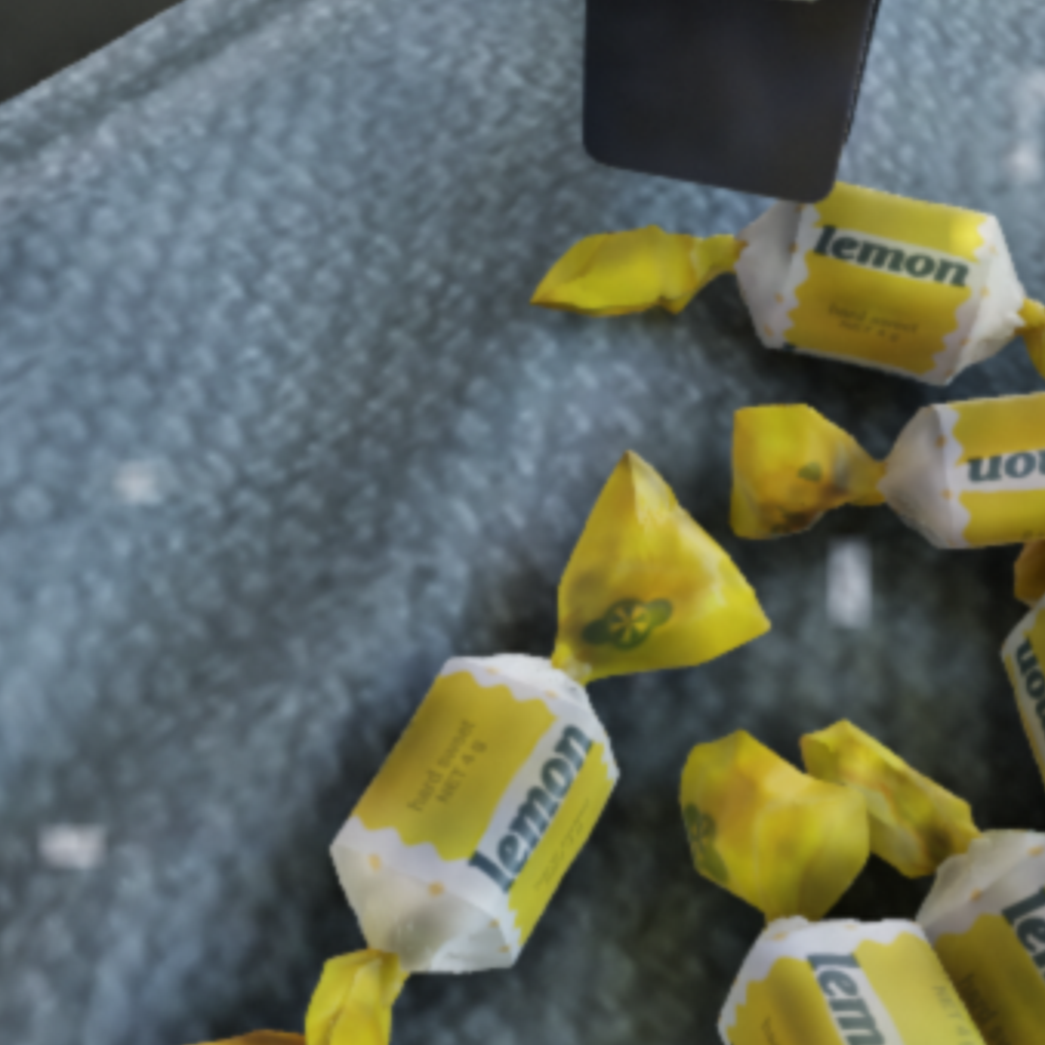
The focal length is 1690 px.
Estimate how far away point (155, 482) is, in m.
0.152
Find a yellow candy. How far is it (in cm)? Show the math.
Location: (907, 288)
Edge pixels: (857, 366), (891, 194)
Size in the image = √((891 − 857)² + (366 − 194)²) = 175 px
Actual size ≈ 1.6 cm
Distance from the camera = focal length × actual size / size in the image = 1690 × 1.6 / 175 = 15.5 cm
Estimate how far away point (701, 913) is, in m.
0.135
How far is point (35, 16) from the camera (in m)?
0.191
